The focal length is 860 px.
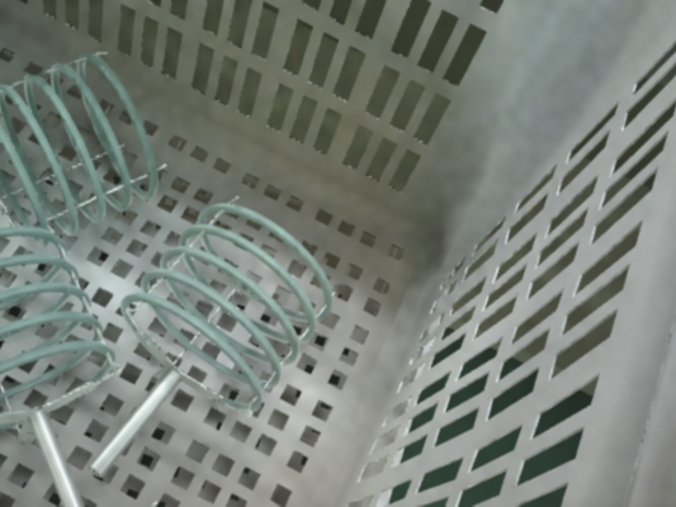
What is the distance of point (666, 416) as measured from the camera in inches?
8.94

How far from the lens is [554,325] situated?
0.36 meters

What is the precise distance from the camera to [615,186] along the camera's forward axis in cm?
125.3

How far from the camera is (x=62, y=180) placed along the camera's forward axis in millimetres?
538

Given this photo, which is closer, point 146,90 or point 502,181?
point 502,181

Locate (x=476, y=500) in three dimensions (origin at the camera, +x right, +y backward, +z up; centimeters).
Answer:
(16.5, -103.5, -29.5)

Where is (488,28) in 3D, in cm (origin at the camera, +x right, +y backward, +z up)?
(8.9, -51.1, 13.2)

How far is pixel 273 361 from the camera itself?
0.52m

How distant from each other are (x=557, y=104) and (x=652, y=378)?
300 millimetres

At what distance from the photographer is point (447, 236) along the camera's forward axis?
652 mm

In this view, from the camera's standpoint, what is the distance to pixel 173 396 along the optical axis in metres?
0.58

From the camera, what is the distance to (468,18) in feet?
1.68

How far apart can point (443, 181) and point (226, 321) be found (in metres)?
0.19

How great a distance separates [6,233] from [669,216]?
0.37 metres

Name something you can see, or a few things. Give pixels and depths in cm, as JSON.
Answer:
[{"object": "white basket", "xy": [624, 448], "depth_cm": 23.5}]

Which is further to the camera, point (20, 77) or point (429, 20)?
point (20, 77)

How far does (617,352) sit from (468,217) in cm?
34.6

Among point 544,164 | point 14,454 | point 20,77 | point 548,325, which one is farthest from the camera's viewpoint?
point 20,77
